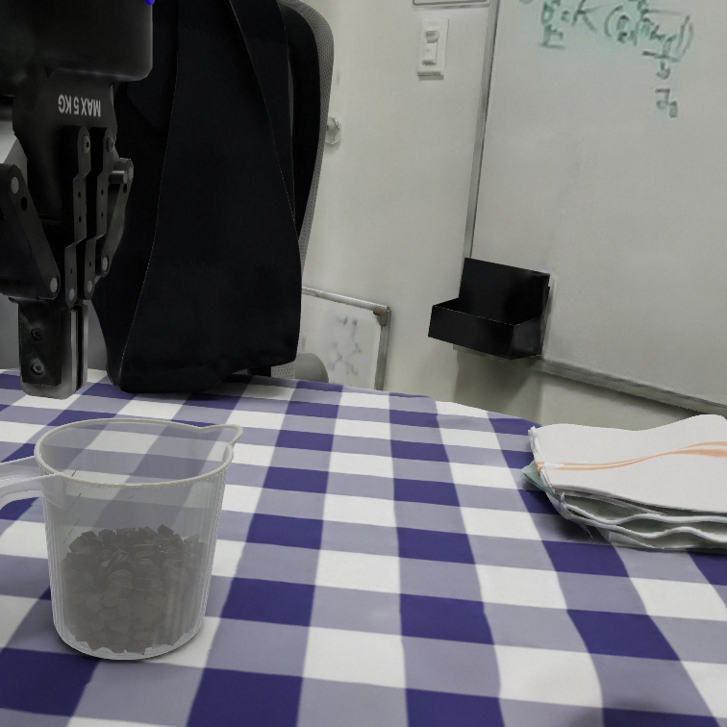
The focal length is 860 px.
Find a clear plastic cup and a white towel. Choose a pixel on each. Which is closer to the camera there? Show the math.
Clear plastic cup: pixel (122, 594), depth ≈ 35.3 cm
White towel: pixel (709, 503), depth ≈ 52.1 cm
Depths: 35.3 < 52.1
Answer: clear plastic cup
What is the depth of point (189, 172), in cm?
70.6
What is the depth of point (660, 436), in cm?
63.7
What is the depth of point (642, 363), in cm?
158.3
